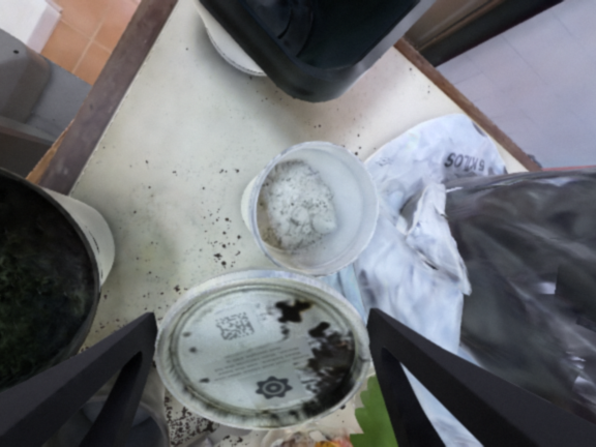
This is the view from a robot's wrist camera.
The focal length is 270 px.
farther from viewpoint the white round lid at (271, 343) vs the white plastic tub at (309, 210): white plastic tub
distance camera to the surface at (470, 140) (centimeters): 29.8
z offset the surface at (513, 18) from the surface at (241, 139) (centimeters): 71.1
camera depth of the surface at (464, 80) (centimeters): 142.5
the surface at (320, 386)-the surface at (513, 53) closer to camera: surface at (320, 386)
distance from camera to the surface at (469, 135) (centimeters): 29.7
